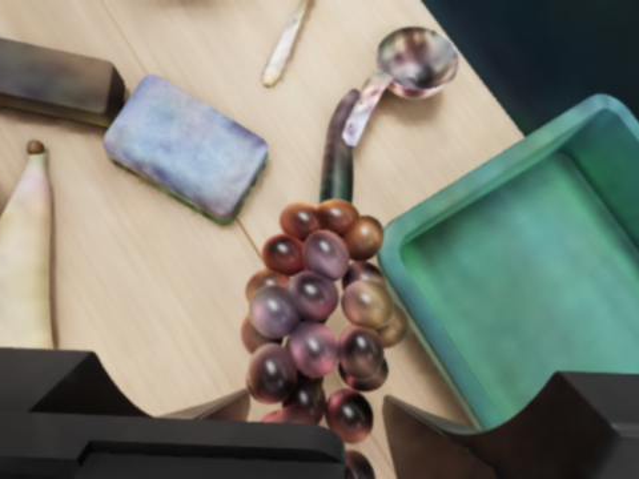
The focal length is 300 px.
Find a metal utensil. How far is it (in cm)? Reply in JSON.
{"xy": [268, 73], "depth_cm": 27.7}
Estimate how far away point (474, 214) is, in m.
0.283
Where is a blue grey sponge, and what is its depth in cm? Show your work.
Pixel: (222, 181)
Endpoints: (121, 111), (252, 190)
Apparent span = √((252 − 121)² + (190 − 111)²) = 153 px
Actual span ≈ 11.6 cm
Depth = focal length × actual span ÷ apparent span = 300 × 11.6 ÷ 153 = 22.7 cm
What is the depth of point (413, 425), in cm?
10.5
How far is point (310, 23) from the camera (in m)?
0.301
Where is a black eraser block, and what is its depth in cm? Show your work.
Pixel: (87, 99)
Endpoints: (9, 107), (22, 42)
Apparent span = √((22 − 9)² + (107 − 42)²) = 66 px
Actual span ≈ 4.9 cm
Depth = focal length × actual span ÷ apparent span = 300 × 4.9 ÷ 66 = 22.3 cm
